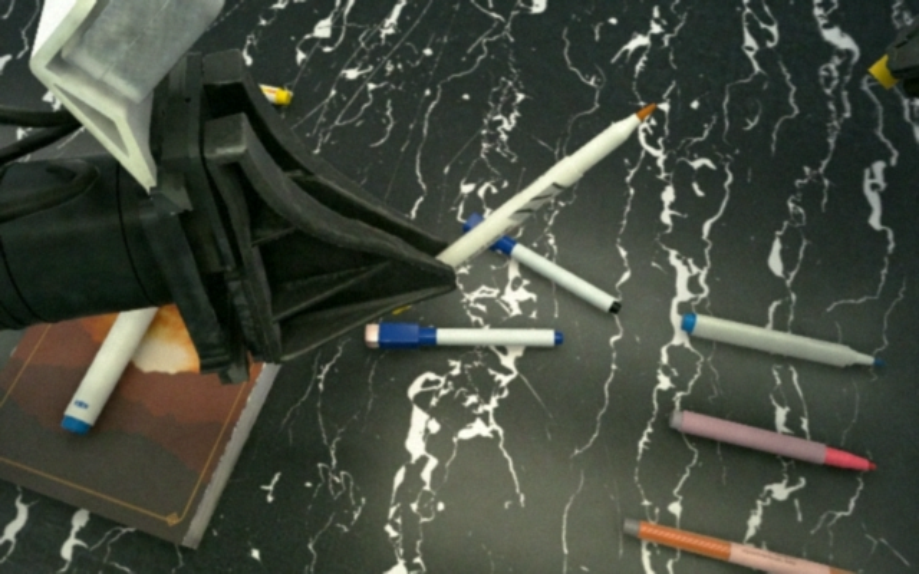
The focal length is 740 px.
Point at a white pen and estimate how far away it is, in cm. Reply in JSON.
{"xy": [473, 238], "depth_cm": 30.3}
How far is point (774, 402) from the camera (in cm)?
41.7
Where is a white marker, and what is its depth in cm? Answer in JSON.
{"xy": [583, 287], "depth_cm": 43.8}
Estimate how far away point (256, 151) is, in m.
0.23
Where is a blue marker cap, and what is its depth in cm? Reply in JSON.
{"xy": [379, 339], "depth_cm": 42.3}
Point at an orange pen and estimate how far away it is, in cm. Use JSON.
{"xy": [766, 563], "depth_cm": 37.2}
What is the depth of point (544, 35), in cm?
53.5
